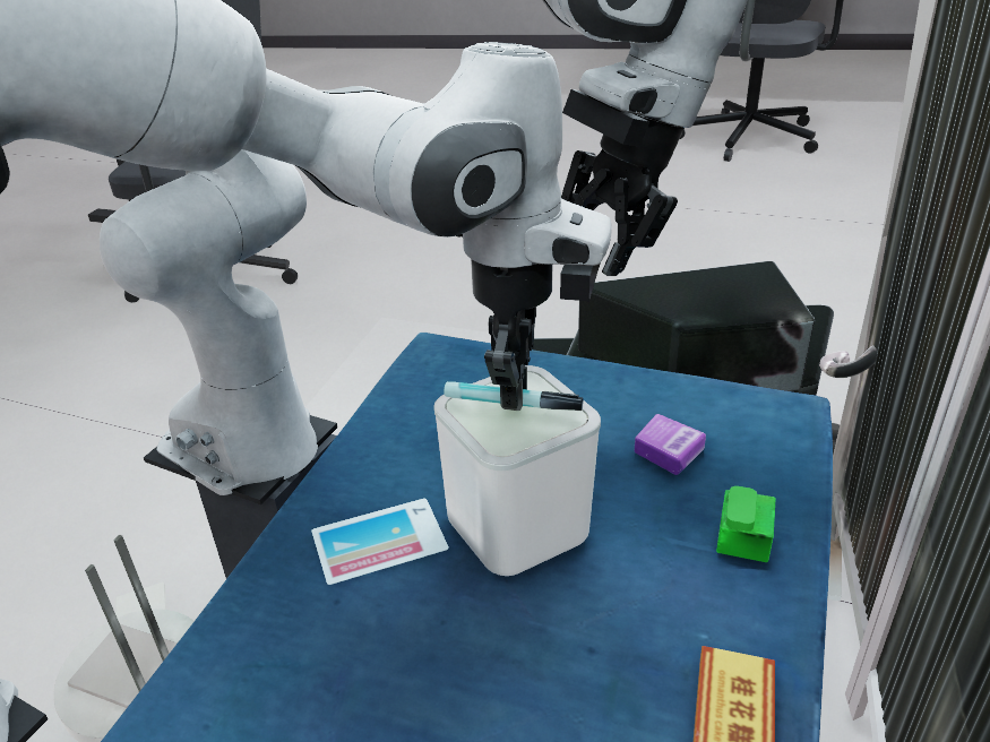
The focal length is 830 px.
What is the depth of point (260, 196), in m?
0.916
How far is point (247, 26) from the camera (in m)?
0.489
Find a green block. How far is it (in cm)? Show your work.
Position in the image: (749, 518)
Endpoints: (742, 557), (753, 489)
Apparent span = √((753 - 742)² + (557 - 489)²) = 69 px
True span ≈ 7.4 cm
Distance = focal length · true span / apparent span = 830 · 7.4 / 69 = 89.0 cm
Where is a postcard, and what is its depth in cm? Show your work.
Position in the image: (413, 534)
Endpoints: (319, 557), (436, 522)
Apparent span = √((436 - 319)² + (557 - 522)²) = 122 px
True span ≈ 14.1 cm
Distance = focal length · true span / apparent span = 830 · 14.1 / 122 = 95.9 cm
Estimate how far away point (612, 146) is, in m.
0.860
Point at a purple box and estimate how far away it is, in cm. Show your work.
Position in the image: (670, 453)
Endpoints: (643, 428), (695, 457)
Apparent span = √((695 - 643)² + (457 - 428)²) = 60 px
True span ≈ 7.0 cm
Distance = focal length · true span / apparent span = 830 · 7.0 / 60 = 96.8 cm
